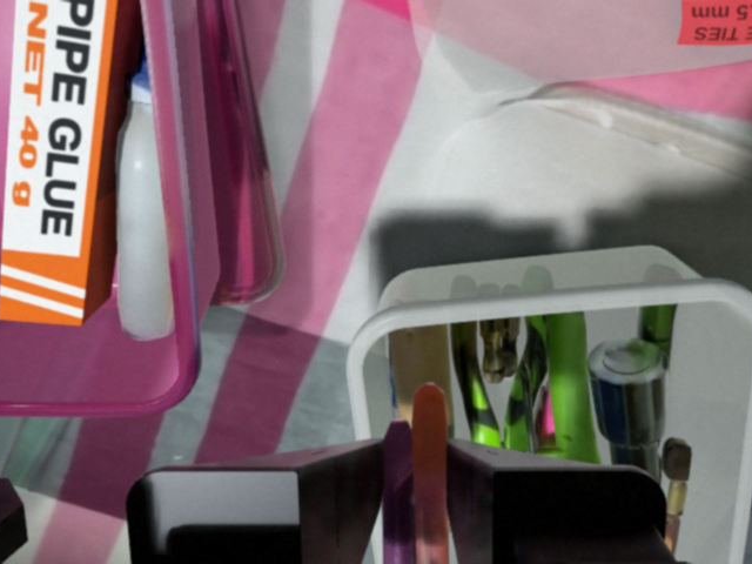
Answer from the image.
Which is nearer to the fingertips of the gripper, the dark metallic stepped cylinder @ (x=612, y=368) or pixel (x=709, y=84)? Format: JSON -> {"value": "dark metallic stepped cylinder @ (x=612, y=368)"}
Calculate the gripper-frame translation, excluding approach, that aligns the gripper with pixel (x=290, y=41). [metres] Format: JSON Positive means right and down. -> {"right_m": -0.053, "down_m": -0.130}
What lateral and vertical jog brings the TCP onto the line toward pixel (x=564, y=106), in metres? Format: JSON Count right and down as positive. -> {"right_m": 0.056, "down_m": -0.107}
Could you estimate how far pixel (x=564, y=106) is from the camera, in metres? Format: JSON -> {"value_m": 0.247}
how far ahead of the gripper tips is pixel (x=290, y=41) along its axis
[metres] Format: JSON -> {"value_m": 0.082}
